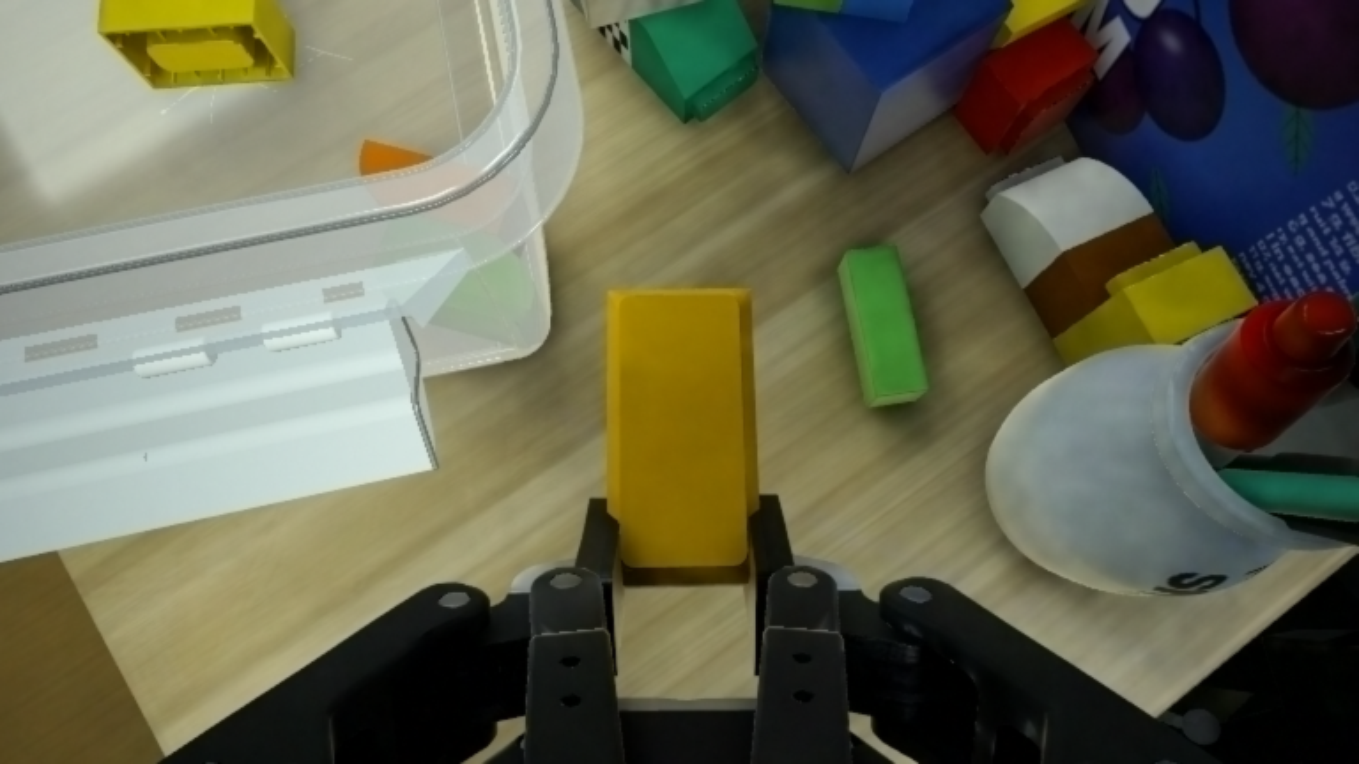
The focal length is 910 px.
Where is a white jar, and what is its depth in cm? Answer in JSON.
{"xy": [1133, 481], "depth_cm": 20.5}
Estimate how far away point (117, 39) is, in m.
0.288
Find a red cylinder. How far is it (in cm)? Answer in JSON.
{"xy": [1243, 409], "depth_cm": 18.1}
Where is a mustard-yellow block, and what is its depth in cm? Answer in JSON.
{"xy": [673, 511], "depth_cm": 18.5}
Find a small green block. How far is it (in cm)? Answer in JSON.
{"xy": [882, 354], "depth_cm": 27.6}
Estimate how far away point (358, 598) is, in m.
0.273
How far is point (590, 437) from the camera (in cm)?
28.6
